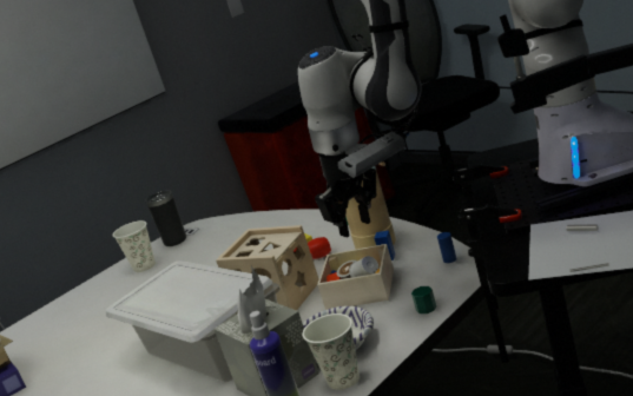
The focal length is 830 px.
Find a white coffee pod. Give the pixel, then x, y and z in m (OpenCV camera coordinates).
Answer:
[369,269], at (0.105, 0.141, 1.630)

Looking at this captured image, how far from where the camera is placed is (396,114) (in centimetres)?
142.2

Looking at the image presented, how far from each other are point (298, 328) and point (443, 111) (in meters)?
2.223

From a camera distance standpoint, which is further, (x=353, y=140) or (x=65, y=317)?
(x=65, y=317)

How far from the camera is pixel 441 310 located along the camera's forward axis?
1552 mm

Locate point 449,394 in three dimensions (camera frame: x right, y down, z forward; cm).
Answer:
(41.0, 60.4, 254.4)

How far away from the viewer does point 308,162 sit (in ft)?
11.723

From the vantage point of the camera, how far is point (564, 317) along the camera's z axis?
5.300ft

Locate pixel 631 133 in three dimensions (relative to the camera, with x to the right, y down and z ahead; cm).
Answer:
(54.4, -11.1, 143.8)

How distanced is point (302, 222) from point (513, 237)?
80.8 cm

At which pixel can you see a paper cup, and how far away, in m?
(342, 358), 1.376 m

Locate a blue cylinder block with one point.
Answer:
(449, 251)

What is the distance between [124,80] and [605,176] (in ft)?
7.589

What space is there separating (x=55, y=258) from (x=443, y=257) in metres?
1.936

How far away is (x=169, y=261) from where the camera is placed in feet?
7.098

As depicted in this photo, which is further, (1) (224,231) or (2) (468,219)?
(1) (224,231)

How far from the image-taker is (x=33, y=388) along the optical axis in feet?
5.655

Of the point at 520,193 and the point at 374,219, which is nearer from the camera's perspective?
the point at 520,193

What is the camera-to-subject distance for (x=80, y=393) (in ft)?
5.409

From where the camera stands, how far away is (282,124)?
344.4cm
